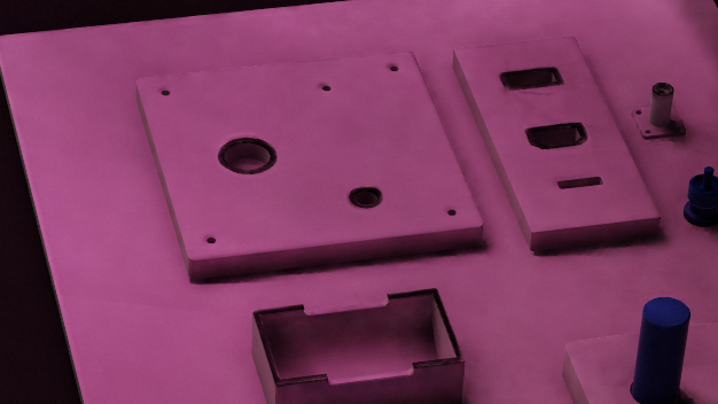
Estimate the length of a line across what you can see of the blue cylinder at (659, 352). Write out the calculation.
True span ≈ 1.6 cm
Opposite edges: (637, 349), (684, 356)
Apparent span = sqrt((684 - 637)^2 + (356 - 349)^2) = 48 px
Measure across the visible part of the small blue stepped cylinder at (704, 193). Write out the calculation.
True span ≈ 2.3 cm
Opposite edges: (701, 227), (707, 166)
Apparent span = sqrt((707 - 701)^2 + (227 - 166)^2) = 61 px
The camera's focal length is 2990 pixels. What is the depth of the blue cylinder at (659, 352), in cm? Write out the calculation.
Distance = focal length * true span / apparent span = 2990 * 1.6 / 48 = 99.7 cm
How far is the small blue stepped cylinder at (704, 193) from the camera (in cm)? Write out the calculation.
Distance = focal length * true span / apparent span = 2990 * 2.3 / 61 = 112.7 cm
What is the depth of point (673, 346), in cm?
100.3
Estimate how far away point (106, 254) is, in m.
1.086
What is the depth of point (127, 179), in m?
1.118
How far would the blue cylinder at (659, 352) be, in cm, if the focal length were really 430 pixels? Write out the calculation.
Distance = focal length * true span / apparent span = 430 * 1.6 / 48 = 14.3 cm
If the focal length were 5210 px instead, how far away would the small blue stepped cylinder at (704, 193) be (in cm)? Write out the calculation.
Distance = focal length * true span / apparent span = 5210 * 2.3 / 61 = 196.4 cm
